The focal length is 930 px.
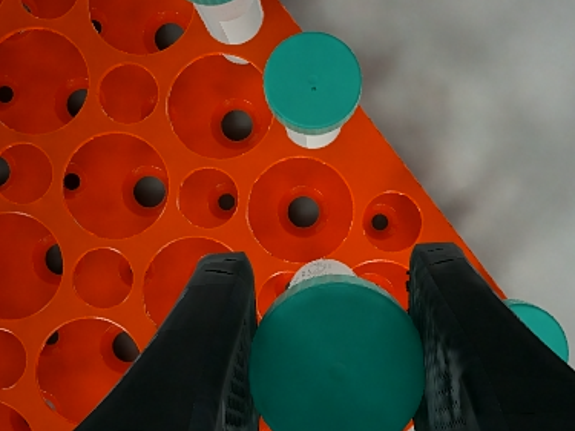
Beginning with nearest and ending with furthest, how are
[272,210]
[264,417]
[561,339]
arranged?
1. [264,417]
2. [561,339]
3. [272,210]

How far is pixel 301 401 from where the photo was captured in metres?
0.108

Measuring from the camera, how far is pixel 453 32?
1.028 ft

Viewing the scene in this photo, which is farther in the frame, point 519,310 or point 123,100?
point 123,100

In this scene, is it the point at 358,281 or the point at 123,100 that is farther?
the point at 123,100

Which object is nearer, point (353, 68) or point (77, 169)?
point (353, 68)

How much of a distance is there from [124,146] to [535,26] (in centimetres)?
14.5

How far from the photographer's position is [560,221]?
312 millimetres

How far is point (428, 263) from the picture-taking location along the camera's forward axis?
109mm

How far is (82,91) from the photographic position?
318 mm

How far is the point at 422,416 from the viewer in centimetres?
11.2

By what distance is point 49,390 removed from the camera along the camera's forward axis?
0.308 m

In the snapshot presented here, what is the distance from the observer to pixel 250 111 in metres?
0.308

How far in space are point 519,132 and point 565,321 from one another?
0.218ft

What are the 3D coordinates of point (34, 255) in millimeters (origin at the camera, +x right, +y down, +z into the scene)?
(-82, 13, 308)

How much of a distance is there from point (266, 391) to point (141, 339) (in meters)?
0.155

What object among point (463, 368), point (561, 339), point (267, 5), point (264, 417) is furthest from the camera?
point (267, 5)

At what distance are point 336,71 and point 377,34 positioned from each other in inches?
4.92

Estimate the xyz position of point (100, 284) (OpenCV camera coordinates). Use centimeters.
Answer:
(-6.1, 2.2, 30.7)

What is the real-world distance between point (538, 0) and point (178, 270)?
6.01 inches

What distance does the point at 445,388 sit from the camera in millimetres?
97

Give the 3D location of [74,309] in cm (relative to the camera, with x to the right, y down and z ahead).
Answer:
(-5.8, 2.6, 25.9)

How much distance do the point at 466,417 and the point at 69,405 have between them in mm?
242
